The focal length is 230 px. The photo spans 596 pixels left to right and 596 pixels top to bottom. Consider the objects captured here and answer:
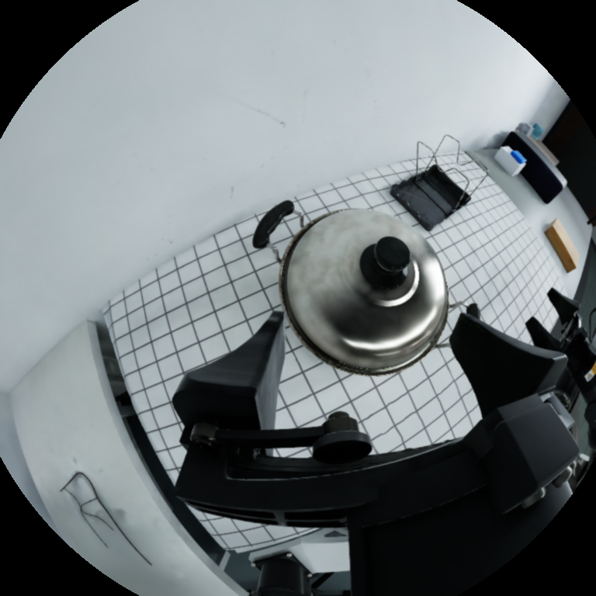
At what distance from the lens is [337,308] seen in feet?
0.74

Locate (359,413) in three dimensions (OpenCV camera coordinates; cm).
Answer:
(9.9, 18.6, 33.4)

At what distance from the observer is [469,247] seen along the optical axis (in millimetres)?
440

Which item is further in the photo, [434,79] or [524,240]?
[524,240]

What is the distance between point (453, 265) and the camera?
42.3 centimetres

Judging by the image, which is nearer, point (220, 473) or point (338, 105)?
point (220, 473)

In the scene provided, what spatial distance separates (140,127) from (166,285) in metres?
0.30

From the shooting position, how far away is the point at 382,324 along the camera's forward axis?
21.8 centimetres

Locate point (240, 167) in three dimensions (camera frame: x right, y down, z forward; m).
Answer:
(-0.094, -0.215, 0.333)

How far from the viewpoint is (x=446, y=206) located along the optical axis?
476 mm

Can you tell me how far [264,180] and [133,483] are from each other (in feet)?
2.15

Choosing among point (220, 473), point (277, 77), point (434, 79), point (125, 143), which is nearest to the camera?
point (220, 473)

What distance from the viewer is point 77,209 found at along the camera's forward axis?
0.21 meters

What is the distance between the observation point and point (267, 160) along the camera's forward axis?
0.35 metres

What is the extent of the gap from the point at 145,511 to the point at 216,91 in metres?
0.72

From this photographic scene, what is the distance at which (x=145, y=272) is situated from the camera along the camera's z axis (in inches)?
16.11

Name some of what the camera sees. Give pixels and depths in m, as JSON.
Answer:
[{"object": "white box", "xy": [512, 164], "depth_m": 0.530}, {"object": "large black box", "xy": [529, 171], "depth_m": 0.531}, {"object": "black rack", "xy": [424, 188], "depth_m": 0.493}, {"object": "silver pot lid", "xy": [370, 303], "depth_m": 0.223}, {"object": "orange box", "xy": [553, 233], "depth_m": 0.437}]

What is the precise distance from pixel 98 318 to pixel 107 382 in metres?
0.16
